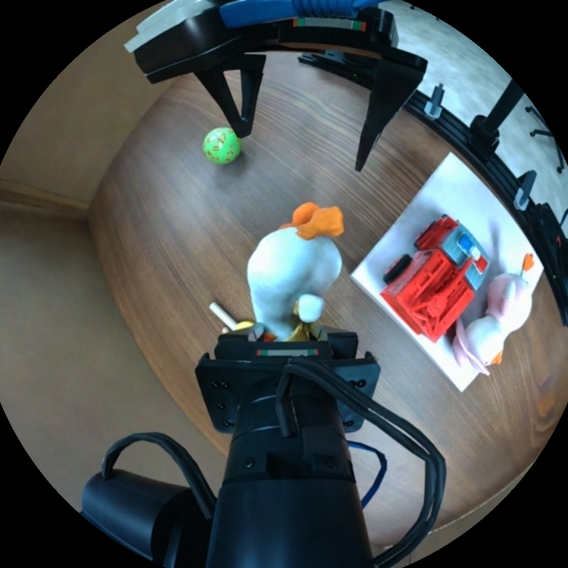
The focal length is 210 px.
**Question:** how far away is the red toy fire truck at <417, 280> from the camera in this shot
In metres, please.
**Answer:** 0.115 m.

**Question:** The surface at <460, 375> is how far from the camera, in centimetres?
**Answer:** 15.5 cm.

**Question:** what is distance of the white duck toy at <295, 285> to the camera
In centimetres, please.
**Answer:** 14.9 cm.

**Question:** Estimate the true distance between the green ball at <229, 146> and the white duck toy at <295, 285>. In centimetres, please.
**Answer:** 26.8 cm.

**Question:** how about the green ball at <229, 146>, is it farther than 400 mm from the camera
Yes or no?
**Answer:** No.

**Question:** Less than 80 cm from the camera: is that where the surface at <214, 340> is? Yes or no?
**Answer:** Yes.

